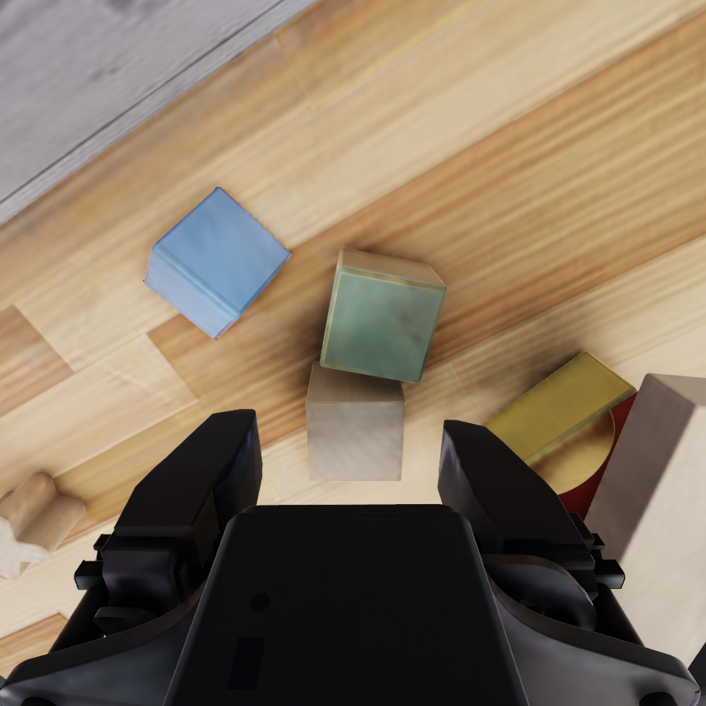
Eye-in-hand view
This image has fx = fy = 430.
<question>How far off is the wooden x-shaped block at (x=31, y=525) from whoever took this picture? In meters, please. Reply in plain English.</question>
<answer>About 0.158 meters.</answer>
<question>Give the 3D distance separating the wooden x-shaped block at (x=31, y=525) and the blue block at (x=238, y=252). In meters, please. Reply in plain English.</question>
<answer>Looks like 0.133 meters.</answer>
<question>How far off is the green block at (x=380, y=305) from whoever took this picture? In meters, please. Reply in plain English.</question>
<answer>Approximately 0.112 meters.</answer>
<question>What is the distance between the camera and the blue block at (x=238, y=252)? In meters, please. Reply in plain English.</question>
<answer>Its depth is about 0.126 meters.</answer>
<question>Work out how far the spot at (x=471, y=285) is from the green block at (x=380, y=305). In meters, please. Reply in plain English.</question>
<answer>~0.043 meters</answer>
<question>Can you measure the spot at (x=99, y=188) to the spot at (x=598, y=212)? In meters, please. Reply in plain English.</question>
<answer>Roughly 0.152 meters in a straight line.</answer>
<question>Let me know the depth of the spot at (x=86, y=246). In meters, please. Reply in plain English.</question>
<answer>It's about 0.135 meters away.</answer>
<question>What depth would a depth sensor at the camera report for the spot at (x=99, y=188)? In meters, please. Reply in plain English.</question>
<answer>Estimated at 0.129 meters.</answer>
